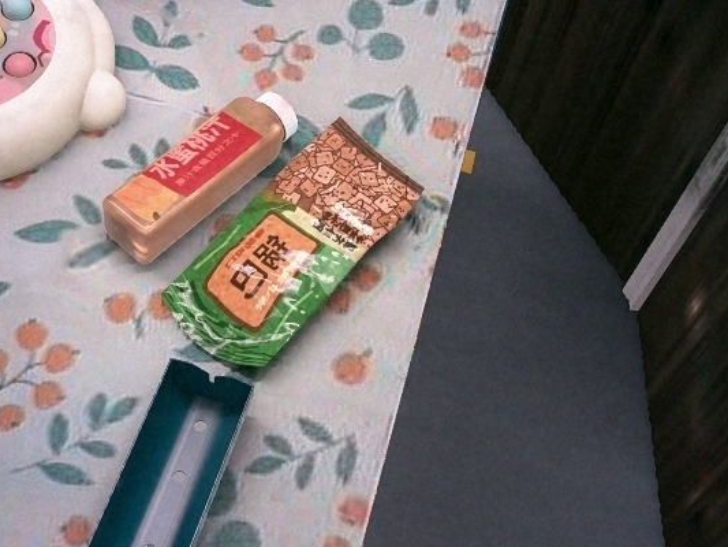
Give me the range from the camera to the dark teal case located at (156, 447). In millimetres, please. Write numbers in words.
seven hundred thirty-eight millimetres
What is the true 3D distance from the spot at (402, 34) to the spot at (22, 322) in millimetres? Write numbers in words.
three hundred ninety-five millimetres
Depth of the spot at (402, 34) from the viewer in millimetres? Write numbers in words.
nine hundred fifty-eight millimetres
